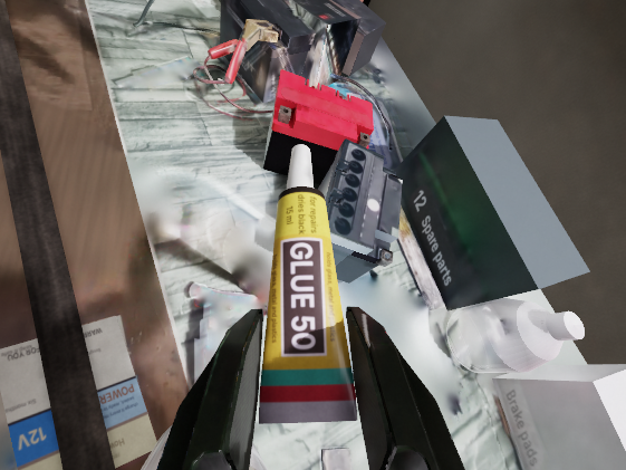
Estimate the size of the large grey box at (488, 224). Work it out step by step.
Real span ≈ 21.6 cm
Edge pixels: (442, 117), (519, 293)
Span in pixels = √((519 − 442)² + (293 − 117)²) = 192 px
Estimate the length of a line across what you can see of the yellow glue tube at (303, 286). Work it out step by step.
Real span ≈ 8.2 cm
Edge pixels: (301, 186), (308, 423)
Span in pixels = √((308 − 301)² + (423 − 186)²) = 237 px
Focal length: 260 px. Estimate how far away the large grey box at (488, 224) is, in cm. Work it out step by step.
Distance from the camera = focal length × real span / span in pixels = 260 × 21.6 / 192 = 29.2 cm
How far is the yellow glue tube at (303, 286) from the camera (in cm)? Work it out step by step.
Distance from the camera = focal length × real span / span in pixels = 260 × 8.2 / 237 = 9.0 cm
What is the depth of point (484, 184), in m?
0.283
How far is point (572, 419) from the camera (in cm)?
25.8
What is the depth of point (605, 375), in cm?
25.5
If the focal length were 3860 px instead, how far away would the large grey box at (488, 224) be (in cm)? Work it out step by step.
Distance from the camera = focal length × real span / span in pixels = 3860 × 21.6 / 192 = 434.2 cm
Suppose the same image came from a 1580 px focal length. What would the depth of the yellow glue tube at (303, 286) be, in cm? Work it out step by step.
Distance from the camera = focal length × real span / span in pixels = 1580 × 8.2 / 237 = 54.7 cm
